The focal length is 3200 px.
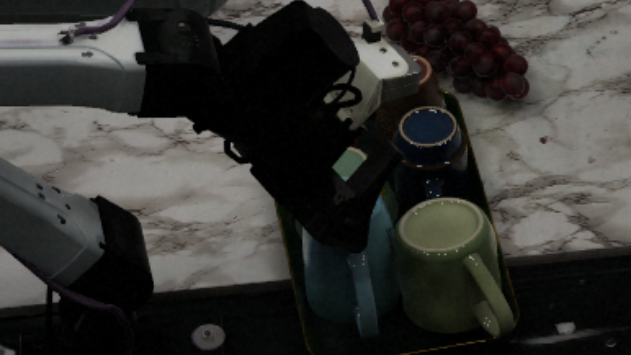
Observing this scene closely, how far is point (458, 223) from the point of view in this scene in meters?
2.688

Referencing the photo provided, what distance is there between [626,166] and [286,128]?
42.8 centimetres

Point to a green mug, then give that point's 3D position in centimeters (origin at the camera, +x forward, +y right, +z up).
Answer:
(451, 300), at (268.1, 11.4, -10.3)

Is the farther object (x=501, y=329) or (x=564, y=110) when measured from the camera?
(x=564, y=110)

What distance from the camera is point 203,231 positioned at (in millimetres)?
2832

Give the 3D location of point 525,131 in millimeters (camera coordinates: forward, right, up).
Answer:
(2890, 190, 41)

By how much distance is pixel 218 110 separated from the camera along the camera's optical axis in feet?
8.154

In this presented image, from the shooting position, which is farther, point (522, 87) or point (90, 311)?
point (522, 87)

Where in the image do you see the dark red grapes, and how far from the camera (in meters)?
(427, 2), 2.964 meters

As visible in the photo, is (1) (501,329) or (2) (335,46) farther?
(1) (501,329)

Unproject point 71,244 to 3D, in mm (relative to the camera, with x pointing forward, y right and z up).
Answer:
(2568, -196, -54)

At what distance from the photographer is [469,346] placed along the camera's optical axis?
2.686 meters

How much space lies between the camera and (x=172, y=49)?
246.4cm

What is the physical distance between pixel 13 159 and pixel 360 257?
15.81 inches

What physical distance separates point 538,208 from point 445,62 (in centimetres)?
19.0

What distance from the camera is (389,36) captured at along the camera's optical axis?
2.978 meters

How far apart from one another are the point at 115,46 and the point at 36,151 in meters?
0.480

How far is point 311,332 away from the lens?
8.941 feet

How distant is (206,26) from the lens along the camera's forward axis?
250.7 cm
